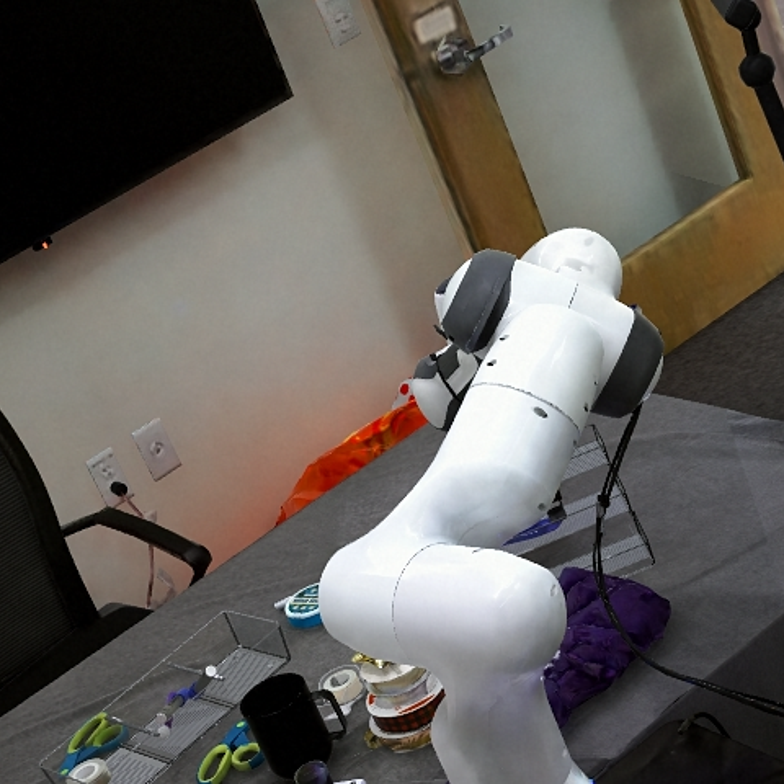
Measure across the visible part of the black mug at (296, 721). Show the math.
Physical size ≈ 10.4 cm
Edge pixels: (256, 742), (336, 702)
Size in pixels = √((336 - 256)² + (742 - 702)²) = 89 px
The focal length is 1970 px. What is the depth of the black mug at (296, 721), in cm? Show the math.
Depth = focal length · physical size / size in pixels = 1970 · 10.4 / 89 = 230.2 cm
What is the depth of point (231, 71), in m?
3.967
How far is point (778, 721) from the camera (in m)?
2.263
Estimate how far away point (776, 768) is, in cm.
199.1
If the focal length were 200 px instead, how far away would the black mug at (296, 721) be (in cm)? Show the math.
Depth = focal length · physical size / size in pixels = 200 · 10.4 / 89 = 23.4 cm
